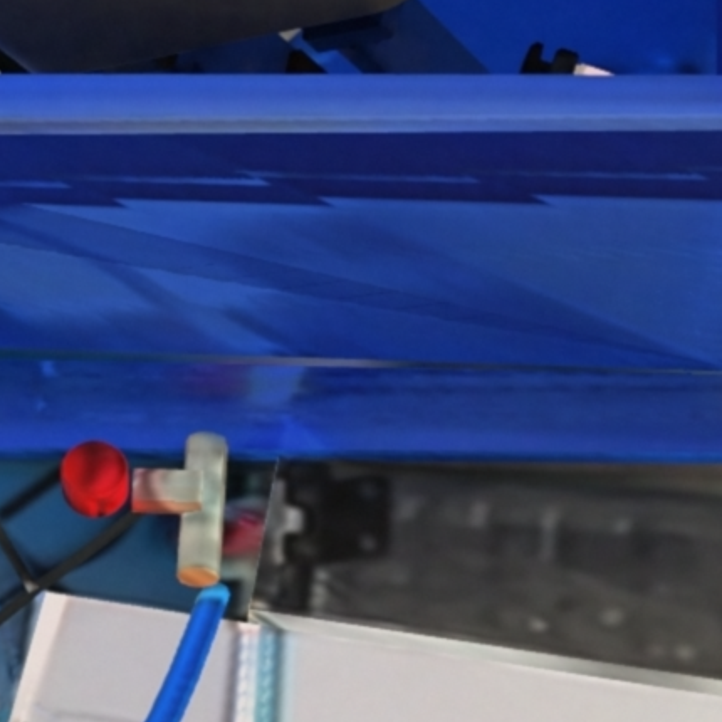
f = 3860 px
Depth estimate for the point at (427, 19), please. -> 104.0 cm, roughly.
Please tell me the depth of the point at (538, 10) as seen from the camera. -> About 114.6 cm.
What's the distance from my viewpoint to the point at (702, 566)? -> Close to 106.7 cm.
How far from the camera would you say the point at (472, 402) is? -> Its depth is about 108.0 cm.
